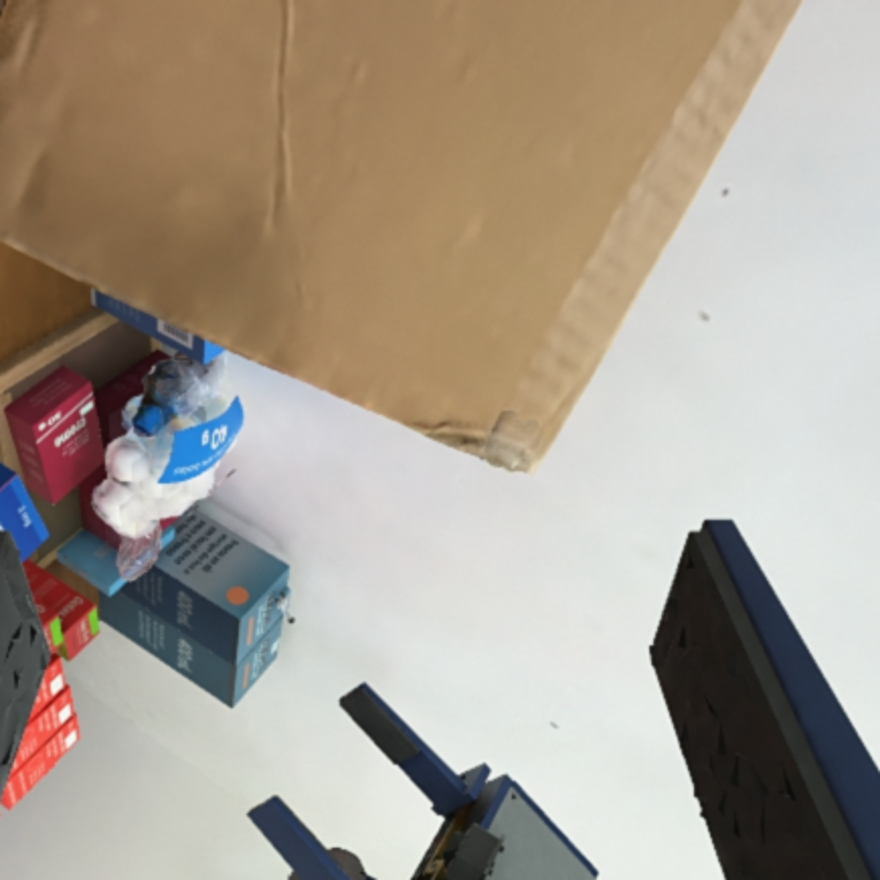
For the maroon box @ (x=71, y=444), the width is 2.3 inches.
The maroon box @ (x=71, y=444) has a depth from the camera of 24.2 inches.
